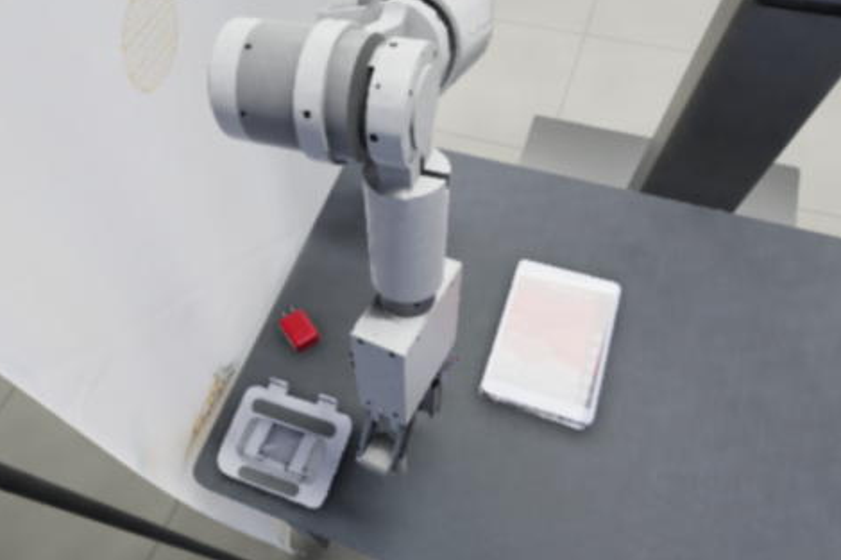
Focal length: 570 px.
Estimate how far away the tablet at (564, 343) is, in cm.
68.4
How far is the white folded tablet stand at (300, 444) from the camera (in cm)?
70.9
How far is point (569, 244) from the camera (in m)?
0.803
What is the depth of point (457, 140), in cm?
189.7
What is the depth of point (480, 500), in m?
0.657
